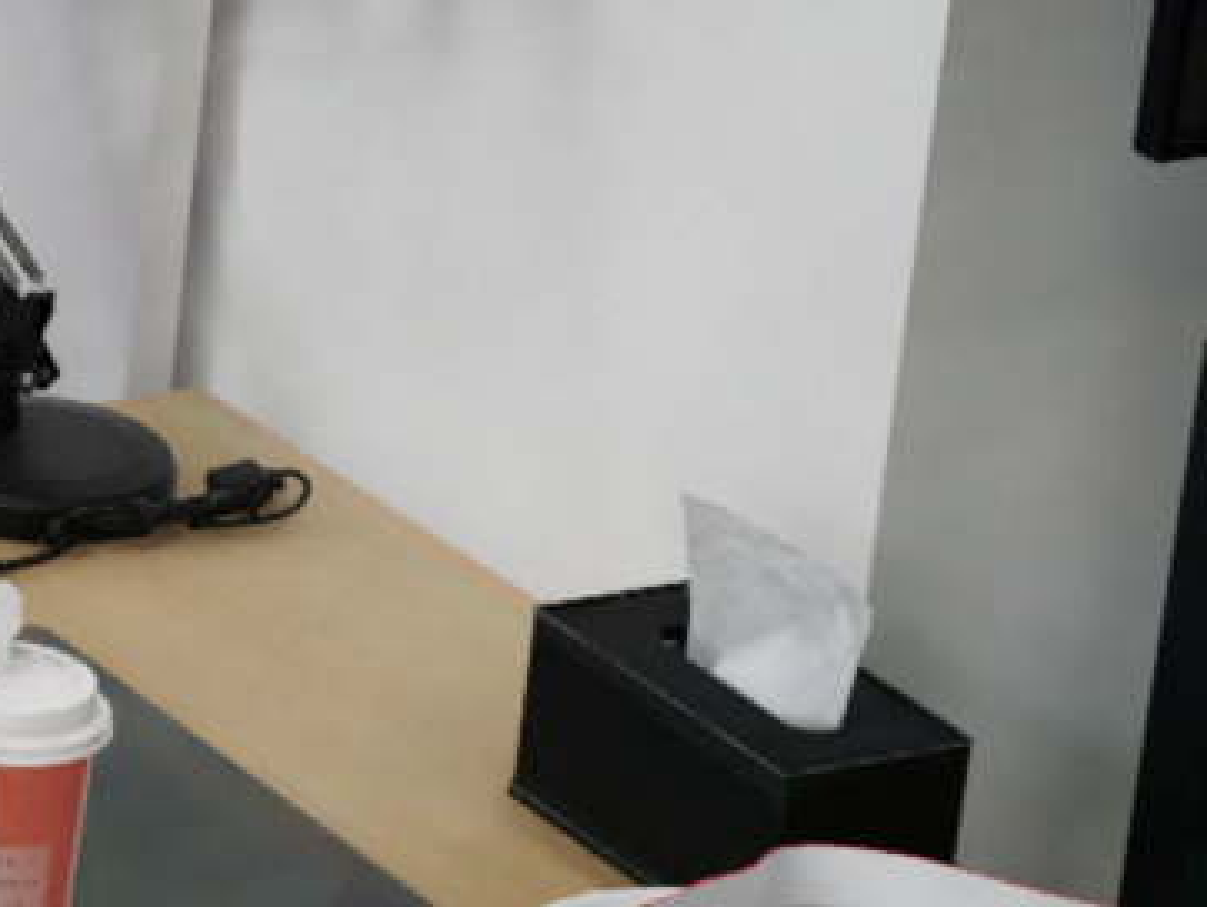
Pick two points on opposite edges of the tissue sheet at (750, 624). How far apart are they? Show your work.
Real span ~ 7.4 cm
Edges: (722, 679), (794, 543)
Span in the image = sqrt((794 - 722)**2 + (679 - 543)**2) = 154 px
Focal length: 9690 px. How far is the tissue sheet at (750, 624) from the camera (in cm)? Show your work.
Distance = focal length * real span / span in the image = 9690 * 7.4 / 154 = 465.6 cm
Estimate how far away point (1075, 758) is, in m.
4.678
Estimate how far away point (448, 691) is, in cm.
464.6
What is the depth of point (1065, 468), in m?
4.594
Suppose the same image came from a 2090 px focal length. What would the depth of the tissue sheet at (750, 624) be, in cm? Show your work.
Distance = focal length * real span / span in the image = 2090 * 7.4 / 154 = 100.4 cm
